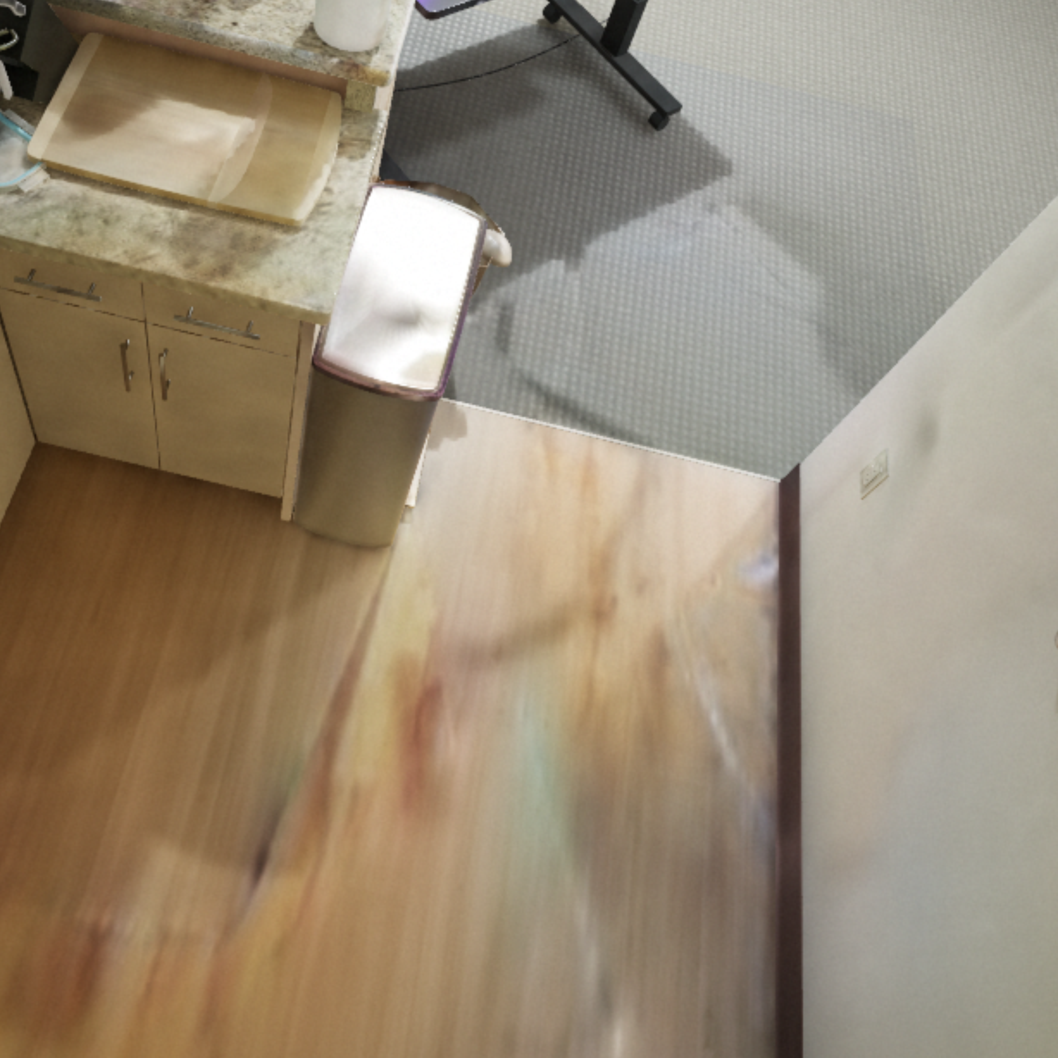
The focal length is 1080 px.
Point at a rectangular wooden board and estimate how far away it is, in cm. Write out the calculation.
Location: (264, 118)
Opposite edges: (53, 95), (332, 163)
Apparent span = √((332 − 53)² + (163 − 95)²) = 287 px
True span ≈ 49.6 cm
Distance from the camera = focal length × true span ÷ apparent span = 1080 × 49.6 ÷ 287 = 186.6 cm
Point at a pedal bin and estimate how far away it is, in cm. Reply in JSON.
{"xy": [390, 298], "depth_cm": 202.9}
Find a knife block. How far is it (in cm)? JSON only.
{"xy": [12, 35], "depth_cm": 172.1}
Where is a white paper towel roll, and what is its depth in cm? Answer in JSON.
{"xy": [362, 21], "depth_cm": 185.5}
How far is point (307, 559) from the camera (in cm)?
246.2
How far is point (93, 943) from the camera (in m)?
2.01
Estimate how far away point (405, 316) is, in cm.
201.4
